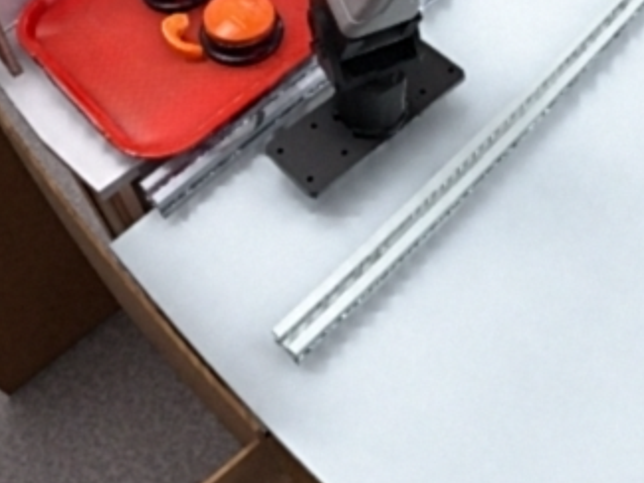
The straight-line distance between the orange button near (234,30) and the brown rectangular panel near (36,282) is twenty-six inches.
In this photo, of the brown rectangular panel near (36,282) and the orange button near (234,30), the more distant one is the brown rectangular panel.
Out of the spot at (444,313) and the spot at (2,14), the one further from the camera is the spot at (2,14).
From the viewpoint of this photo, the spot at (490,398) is twenty-two inches away.
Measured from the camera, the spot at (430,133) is twenty-seven inches away.
